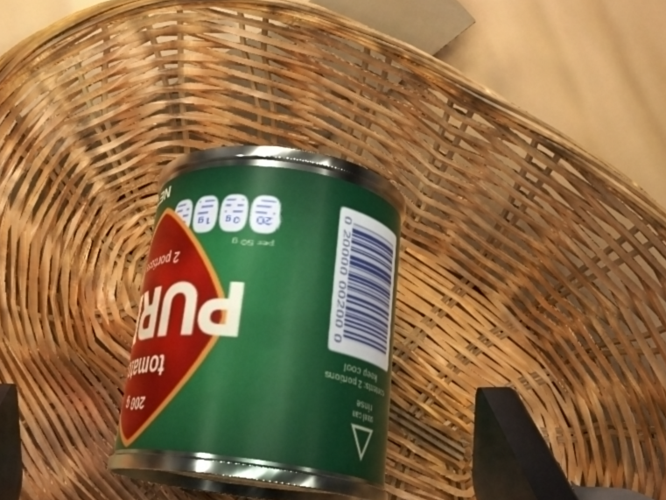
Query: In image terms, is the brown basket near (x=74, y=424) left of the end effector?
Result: yes
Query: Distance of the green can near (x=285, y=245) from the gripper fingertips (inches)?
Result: 1.8 in
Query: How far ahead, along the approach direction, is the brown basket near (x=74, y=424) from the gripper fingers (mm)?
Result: 60 mm
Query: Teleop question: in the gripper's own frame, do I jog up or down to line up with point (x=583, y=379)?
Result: down
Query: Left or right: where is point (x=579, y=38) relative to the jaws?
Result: right
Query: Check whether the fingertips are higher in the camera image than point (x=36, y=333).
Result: no
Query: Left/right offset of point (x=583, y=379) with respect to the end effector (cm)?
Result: 9.6 cm to the right
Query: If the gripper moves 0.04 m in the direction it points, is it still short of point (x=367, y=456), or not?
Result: no
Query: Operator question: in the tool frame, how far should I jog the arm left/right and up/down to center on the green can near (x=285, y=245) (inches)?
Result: 0.3 in to the right, 0.7 in up
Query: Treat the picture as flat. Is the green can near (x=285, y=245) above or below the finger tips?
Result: above
